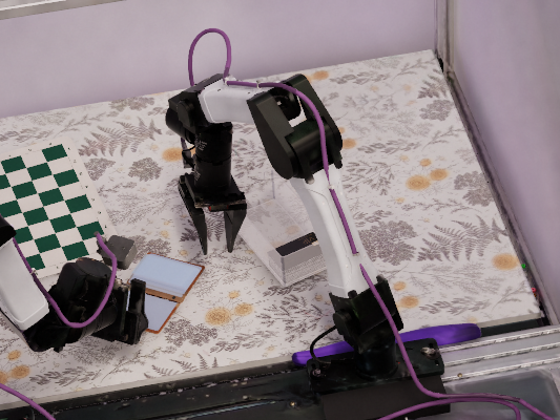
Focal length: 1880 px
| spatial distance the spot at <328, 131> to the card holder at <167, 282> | 1.6 feet. |
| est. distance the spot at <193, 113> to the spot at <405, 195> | 1.5 feet. |
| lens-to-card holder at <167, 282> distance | 9.8 feet. |
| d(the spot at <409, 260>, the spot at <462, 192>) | 0.6 feet. |
